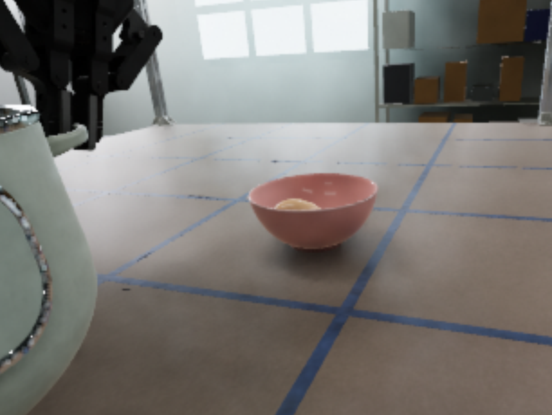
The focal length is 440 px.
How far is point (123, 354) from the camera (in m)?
0.308
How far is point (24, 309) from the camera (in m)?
0.172
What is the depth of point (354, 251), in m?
0.448
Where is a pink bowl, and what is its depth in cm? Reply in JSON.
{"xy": [316, 231], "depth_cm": 40.7}
